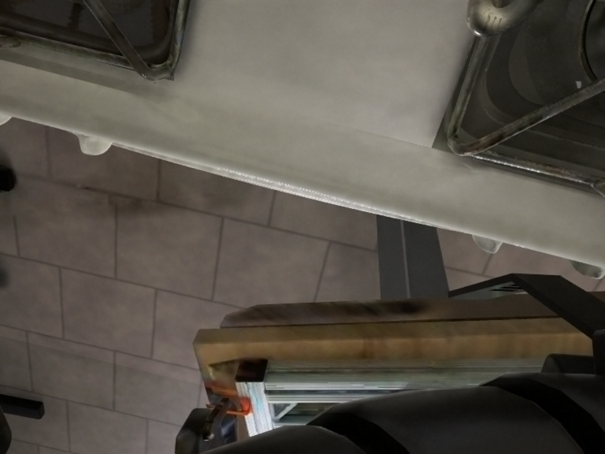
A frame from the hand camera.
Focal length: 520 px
Distance from the spot at pixel x=282, y=254 to the grate seen at x=161, y=72? I need it in inches. Just the number.
46.7

The grate seen at x=161, y=72 is how far from the camera? I need it in inches. Just the number.
12.8

Identify whichever of the spot at pixel x=488, y=21 and the spot at pixel x=454, y=4 lies farther from the camera.
spot at pixel x=454, y=4

please estimate depth for the spot at pixel x=206, y=92
I need it in inches. Just the number.
13.8

depth check: the spot at pixel x=514, y=42 beyond the spot at pixel x=117, y=173?
no

